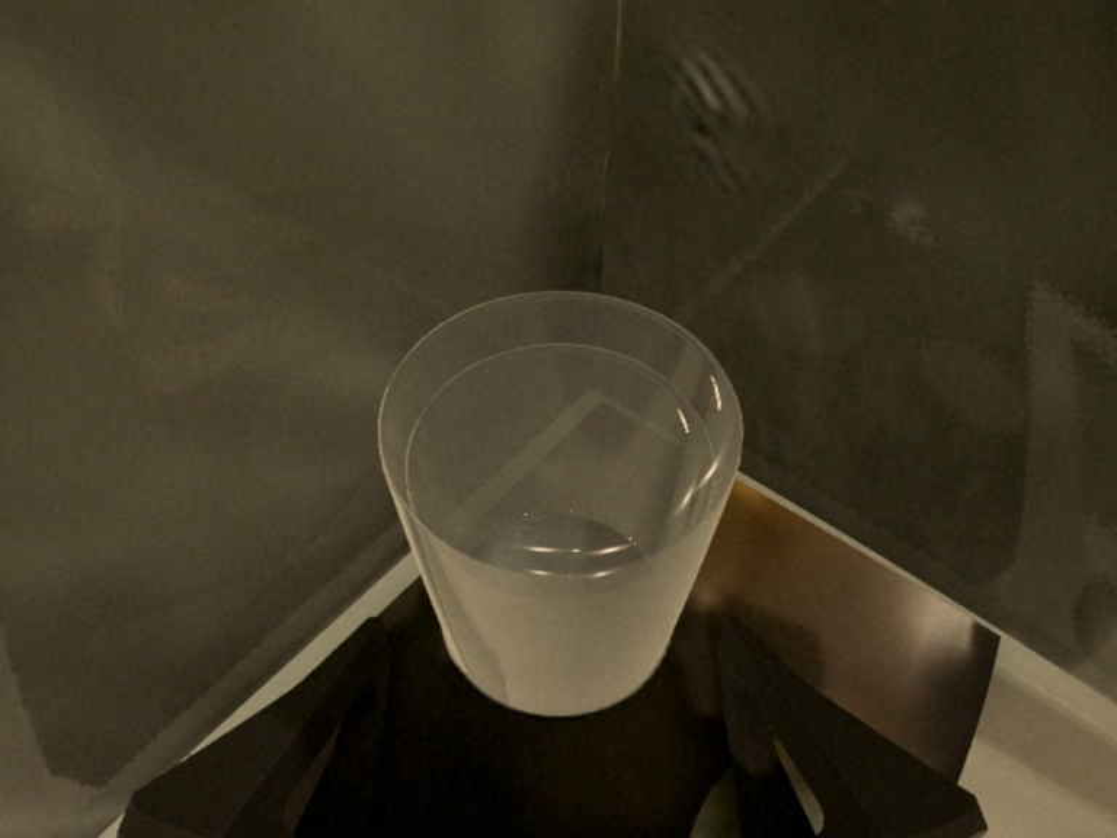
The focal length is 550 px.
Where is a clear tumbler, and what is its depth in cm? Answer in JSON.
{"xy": [610, 460], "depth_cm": 7.9}
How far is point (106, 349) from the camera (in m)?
0.07
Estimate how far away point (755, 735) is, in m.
0.10
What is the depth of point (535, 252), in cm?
16.2
